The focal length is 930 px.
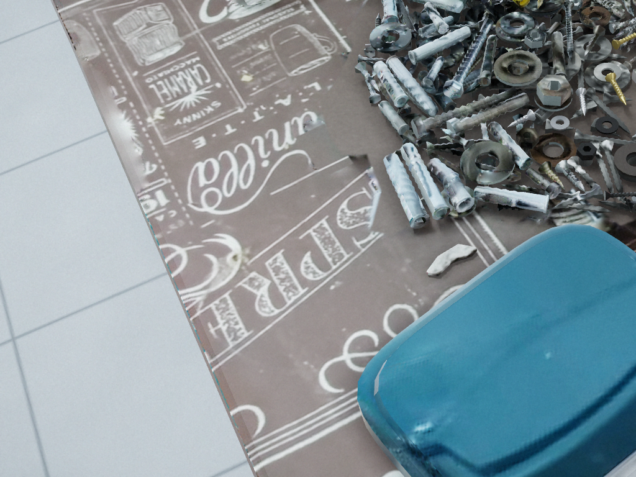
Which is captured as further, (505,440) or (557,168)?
(557,168)

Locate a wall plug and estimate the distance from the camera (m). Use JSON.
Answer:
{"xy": [523, 203], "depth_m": 0.467}

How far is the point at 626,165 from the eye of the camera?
0.476 m

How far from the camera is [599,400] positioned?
0.388 m

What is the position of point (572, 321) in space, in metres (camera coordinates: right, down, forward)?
(0.112, 0.036, 0.411)

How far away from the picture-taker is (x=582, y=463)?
14.79 inches

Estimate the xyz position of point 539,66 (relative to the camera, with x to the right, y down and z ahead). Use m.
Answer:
(0.120, -0.093, 0.506)

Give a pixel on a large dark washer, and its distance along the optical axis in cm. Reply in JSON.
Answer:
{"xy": [629, 149], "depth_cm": 48.1}

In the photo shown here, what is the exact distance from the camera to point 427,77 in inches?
20.15

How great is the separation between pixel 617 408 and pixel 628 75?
21.5 cm

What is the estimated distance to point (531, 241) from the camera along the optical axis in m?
0.448

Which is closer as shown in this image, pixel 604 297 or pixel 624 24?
pixel 604 297

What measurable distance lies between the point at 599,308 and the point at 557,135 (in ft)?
0.407

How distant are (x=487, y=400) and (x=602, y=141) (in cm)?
17.1

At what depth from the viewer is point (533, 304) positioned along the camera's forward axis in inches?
16.50

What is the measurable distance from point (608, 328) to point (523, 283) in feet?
0.141

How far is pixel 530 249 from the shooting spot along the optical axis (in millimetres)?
440

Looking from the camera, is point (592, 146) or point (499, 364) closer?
point (499, 364)

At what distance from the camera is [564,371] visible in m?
0.398
